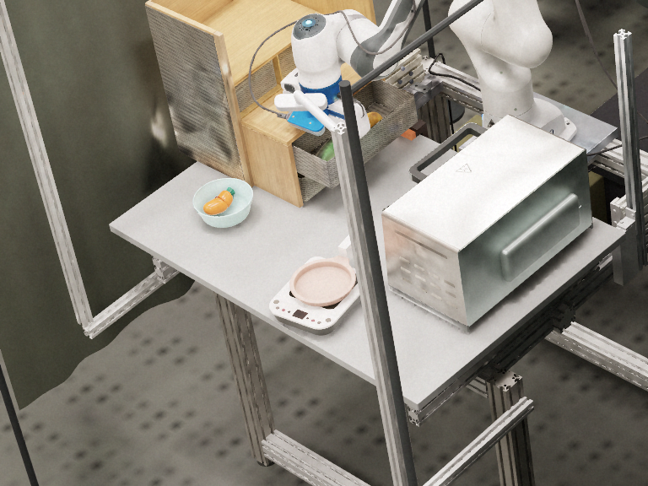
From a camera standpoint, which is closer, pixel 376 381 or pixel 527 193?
pixel 376 381

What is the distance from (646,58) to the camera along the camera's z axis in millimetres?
6566

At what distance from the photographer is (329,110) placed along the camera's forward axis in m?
4.741

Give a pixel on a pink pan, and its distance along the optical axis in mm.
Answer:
(317, 278), 4672 mm

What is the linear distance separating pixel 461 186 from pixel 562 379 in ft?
4.016

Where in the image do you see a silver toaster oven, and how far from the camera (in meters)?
(477, 245), 4.440 meters

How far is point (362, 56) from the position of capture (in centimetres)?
460.7

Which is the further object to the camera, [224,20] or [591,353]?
[591,353]

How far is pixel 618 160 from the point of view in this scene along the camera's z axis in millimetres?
5084

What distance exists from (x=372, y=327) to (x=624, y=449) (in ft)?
4.904

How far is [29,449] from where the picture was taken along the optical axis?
5.718 meters

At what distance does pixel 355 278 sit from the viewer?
4636 millimetres

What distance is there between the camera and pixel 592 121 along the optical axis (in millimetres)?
5153

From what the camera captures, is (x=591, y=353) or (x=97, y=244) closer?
(x=97, y=244)

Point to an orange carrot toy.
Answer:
(223, 201)

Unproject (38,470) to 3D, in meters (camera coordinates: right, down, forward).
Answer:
(-0.693, 0.552, 5.658)

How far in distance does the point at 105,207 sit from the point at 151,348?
834 mm

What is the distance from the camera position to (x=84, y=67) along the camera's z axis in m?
4.969

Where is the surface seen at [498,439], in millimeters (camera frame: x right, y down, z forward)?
(343, 386, 4584)

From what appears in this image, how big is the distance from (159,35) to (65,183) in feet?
1.332
